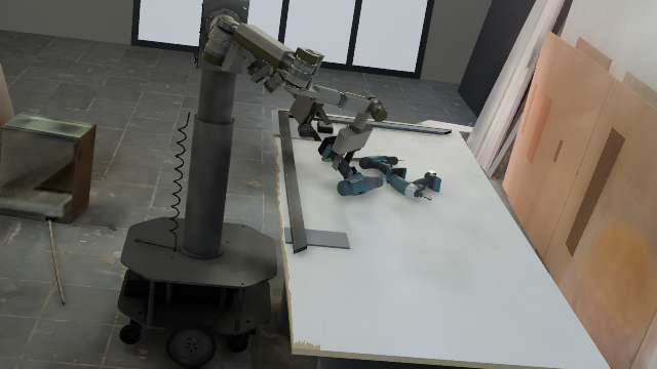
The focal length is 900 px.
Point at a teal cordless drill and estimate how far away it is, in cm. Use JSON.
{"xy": [380, 164], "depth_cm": 352.1}
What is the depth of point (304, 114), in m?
3.436
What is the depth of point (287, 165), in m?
3.421
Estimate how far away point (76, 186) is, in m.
4.585
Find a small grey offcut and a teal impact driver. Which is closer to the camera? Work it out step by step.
Small grey offcut: pixel (322, 238), depth ≈ 289.6 cm
Teal impact driver: pixel (406, 189), depth ≈ 332.8 cm
Depths: 289.6 < 332.8
Closer to the camera: small grey offcut
